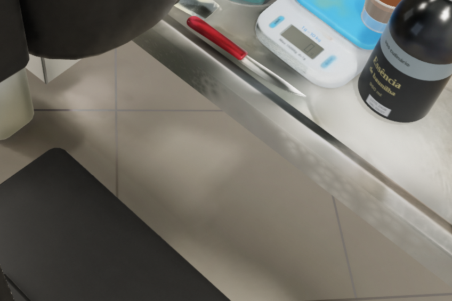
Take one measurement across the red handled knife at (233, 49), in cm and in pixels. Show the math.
Real size: about 17.4 cm
Edge pixels: (188, 18), (298, 95)
Size in pixels = sqrt((298 - 188)^2 + (95 - 18)^2) = 134 px
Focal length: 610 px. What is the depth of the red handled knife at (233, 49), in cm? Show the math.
Depth = focal length * real size / size in pixels = 610 * 17.4 / 134 = 79.2 cm
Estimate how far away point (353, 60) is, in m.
0.763
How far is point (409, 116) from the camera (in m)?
0.726
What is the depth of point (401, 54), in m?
0.663
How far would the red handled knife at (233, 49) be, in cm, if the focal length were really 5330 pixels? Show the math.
Depth = focal length * real size / size in pixels = 5330 * 17.4 / 134 = 692.1 cm
